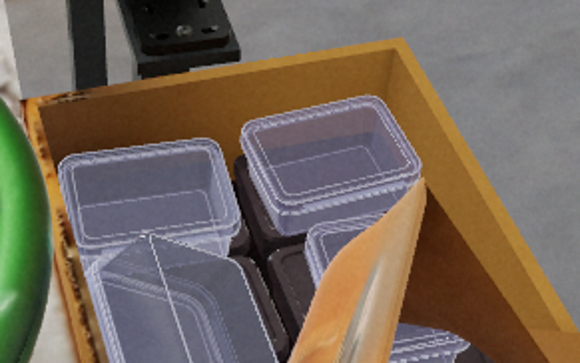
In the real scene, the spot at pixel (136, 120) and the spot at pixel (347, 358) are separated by 437 mm, point to point.
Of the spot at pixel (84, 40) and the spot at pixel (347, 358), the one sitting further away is the spot at pixel (84, 40).
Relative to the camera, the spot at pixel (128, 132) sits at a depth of 937 mm.
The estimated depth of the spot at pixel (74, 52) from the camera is 1626 mm.
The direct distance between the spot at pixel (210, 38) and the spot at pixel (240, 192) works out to 126 mm.
